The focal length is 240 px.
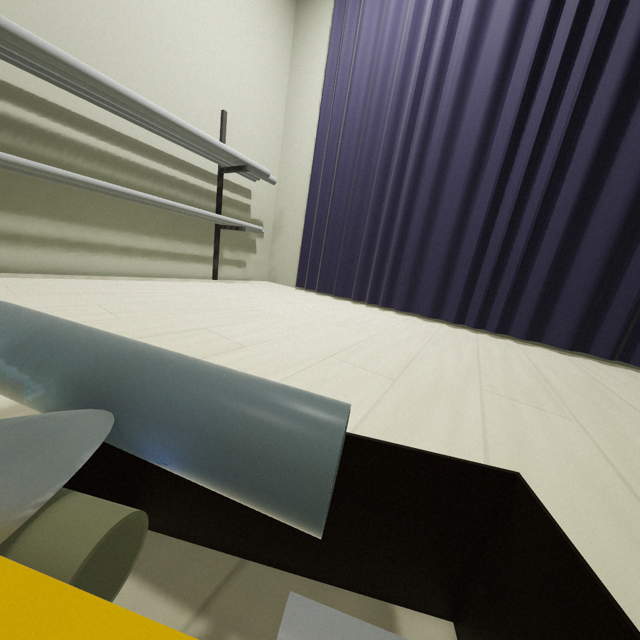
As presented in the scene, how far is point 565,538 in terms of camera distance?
134 millimetres

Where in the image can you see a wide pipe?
[265, 449]

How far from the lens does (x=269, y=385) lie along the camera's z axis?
0.129m

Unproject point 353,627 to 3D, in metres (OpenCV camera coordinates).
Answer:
(0.009, 0.086, 0.067)

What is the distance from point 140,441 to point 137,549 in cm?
4.2

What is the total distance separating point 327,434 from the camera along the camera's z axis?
4.13 inches

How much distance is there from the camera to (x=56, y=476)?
0.088m

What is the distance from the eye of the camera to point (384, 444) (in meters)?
0.186

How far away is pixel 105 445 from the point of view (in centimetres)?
20.0

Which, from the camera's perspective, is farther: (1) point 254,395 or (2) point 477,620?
(2) point 477,620

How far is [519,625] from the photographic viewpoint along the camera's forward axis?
14.6cm

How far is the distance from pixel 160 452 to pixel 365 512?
0.550ft

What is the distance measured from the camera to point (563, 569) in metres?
0.130

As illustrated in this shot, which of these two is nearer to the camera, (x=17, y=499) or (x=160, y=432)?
(x=17, y=499)

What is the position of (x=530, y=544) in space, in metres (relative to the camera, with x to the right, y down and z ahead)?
(0.133, 0.142, 0.152)

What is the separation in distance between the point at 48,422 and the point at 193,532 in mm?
192

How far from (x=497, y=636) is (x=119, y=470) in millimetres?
310

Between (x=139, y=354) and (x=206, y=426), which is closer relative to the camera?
(x=206, y=426)
